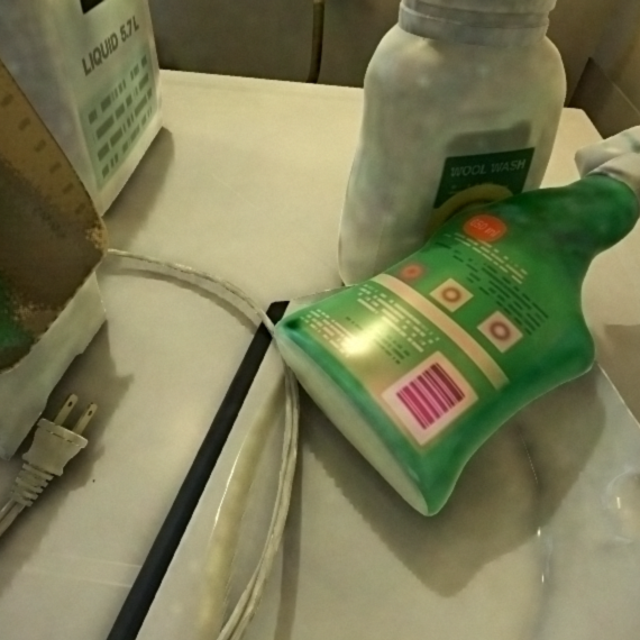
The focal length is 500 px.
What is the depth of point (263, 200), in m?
0.446
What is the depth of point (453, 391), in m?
0.217
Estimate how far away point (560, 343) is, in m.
0.227
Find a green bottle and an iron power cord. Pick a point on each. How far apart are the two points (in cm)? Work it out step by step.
Green bottle: at (399, 357), depth ~ 22.6 cm
Iron power cord: at (55, 456), depth ~ 24.2 cm
Offset across the image ~ 16.9 cm
Depth offset = 24.2 - 22.6 = 1.6 cm
Distance = sqrt(offset across the image**2 + depth offset**2) = sqrt(16.9**2 + 1.6**2) = 17.0 cm
